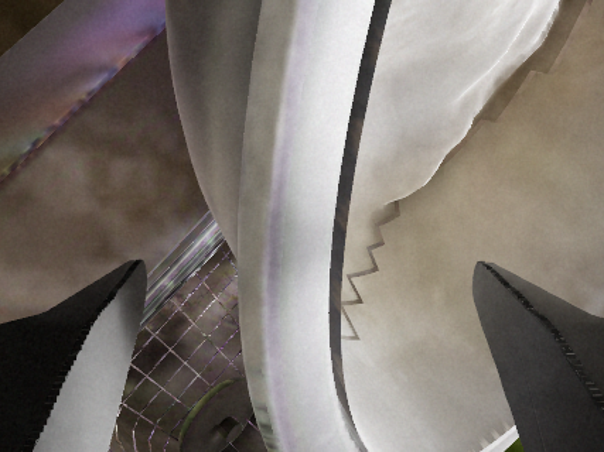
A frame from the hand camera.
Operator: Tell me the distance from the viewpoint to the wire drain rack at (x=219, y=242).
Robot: 11.8 in
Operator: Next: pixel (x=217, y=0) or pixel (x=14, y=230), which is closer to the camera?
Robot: pixel (x=217, y=0)
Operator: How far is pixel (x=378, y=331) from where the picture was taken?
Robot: 10.9 in
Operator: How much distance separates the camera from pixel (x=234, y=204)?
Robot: 6.0 in
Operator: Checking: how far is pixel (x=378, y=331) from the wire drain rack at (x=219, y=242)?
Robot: 3.0 in
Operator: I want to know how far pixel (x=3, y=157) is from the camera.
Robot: 7.7 in
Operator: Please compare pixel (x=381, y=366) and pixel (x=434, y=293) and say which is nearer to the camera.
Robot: pixel (x=381, y=366)
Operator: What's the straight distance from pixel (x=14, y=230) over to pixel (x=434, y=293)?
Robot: 7.3 in
